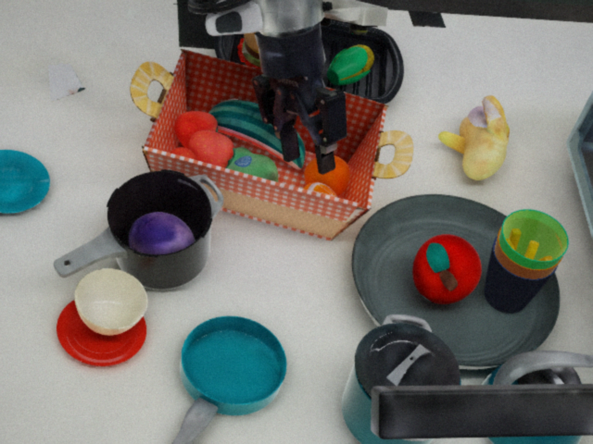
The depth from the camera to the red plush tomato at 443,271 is 138 cm.
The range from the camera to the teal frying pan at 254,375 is 133 cm.
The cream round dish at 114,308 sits 134 cm from the camera.
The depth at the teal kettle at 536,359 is 126 cm.
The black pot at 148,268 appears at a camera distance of 133 cm.
